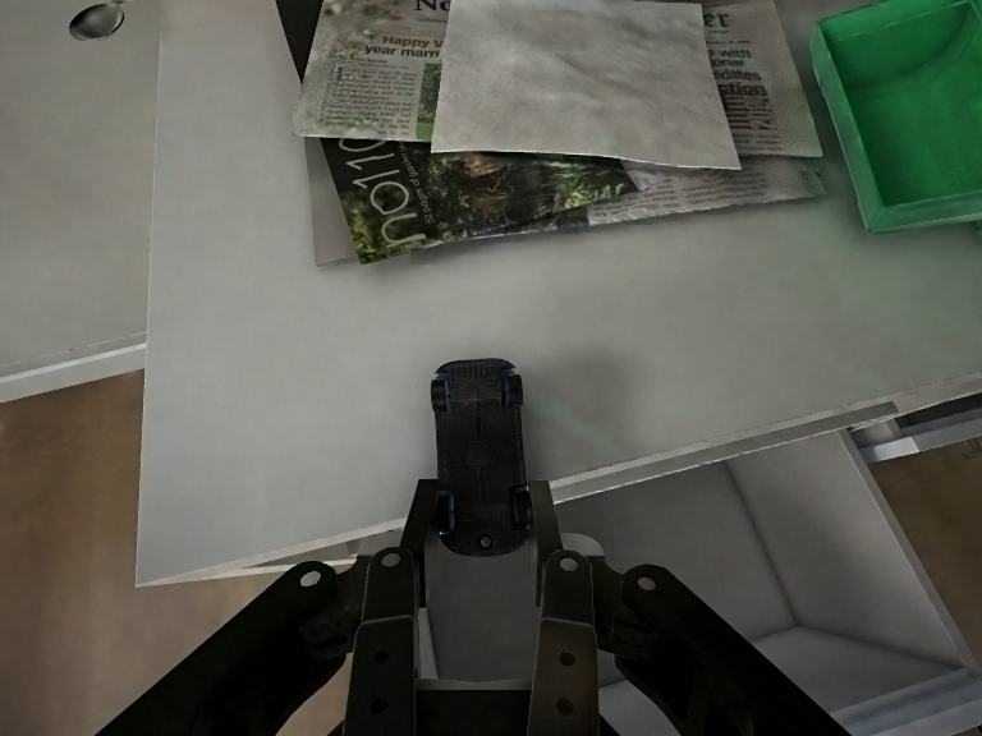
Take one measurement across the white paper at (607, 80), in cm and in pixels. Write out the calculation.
Actual size: about 14.7 cm
Endpoints: (441, 71), (717, 86)
Apparent size = sqrt((717 - 441)^2 + (86 - 71)^2) = 276 px
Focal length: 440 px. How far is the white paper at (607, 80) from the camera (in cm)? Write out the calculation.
Distance from the camera = focal length * actual size / apparent size = 440 * 14.7 / 276 = 23.4 cm
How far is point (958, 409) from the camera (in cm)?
62.1
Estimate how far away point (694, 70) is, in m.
0.24
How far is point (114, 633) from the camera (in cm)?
68.1
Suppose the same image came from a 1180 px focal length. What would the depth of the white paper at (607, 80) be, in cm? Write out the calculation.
Distance from the camera = focal length * actual size / apparent size = 1180 * 14.7 / 276 = 62.8 cm
